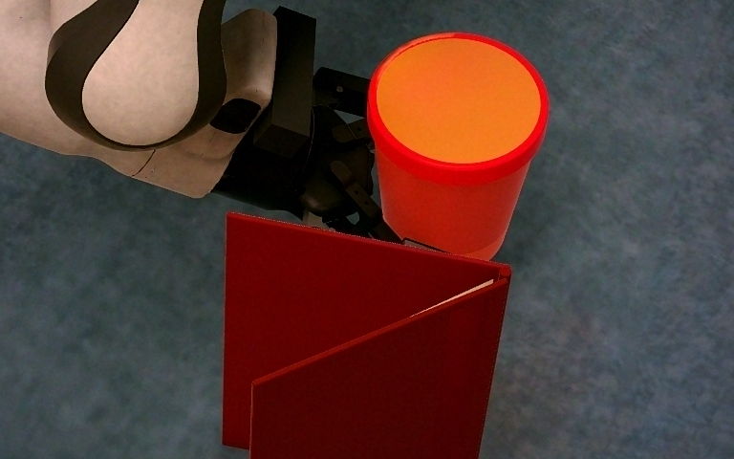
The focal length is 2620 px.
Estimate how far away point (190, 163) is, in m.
1.576
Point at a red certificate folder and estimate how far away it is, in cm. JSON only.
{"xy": [371, 340], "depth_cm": 138.9}
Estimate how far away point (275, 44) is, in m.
1.557
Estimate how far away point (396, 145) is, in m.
1.568
